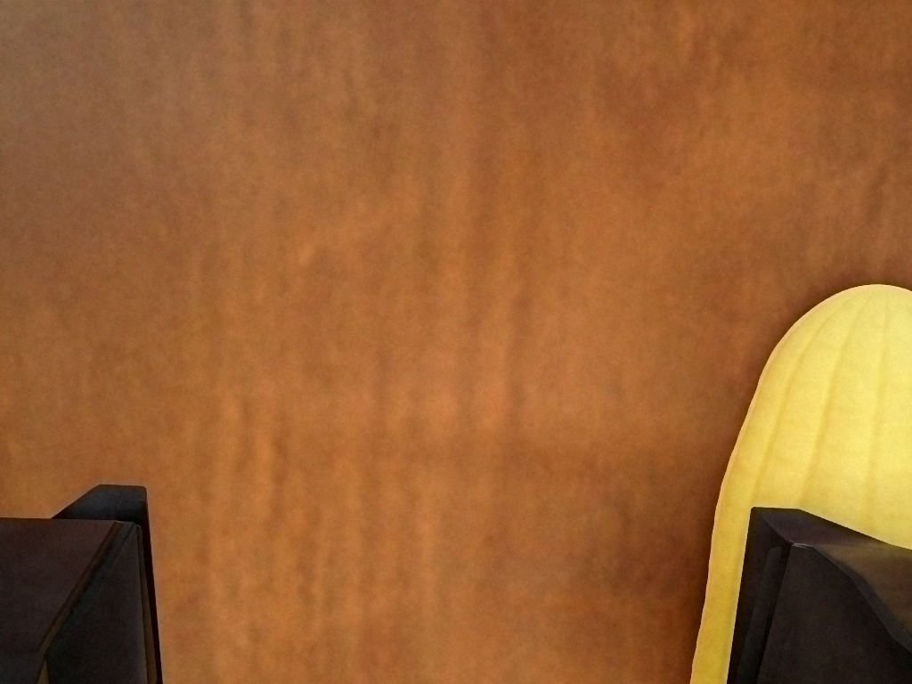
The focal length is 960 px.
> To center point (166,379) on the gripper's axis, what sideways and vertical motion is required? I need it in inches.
1.6 left / 0.2 up
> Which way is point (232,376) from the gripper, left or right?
left
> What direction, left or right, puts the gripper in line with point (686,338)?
right
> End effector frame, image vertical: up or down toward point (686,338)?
up
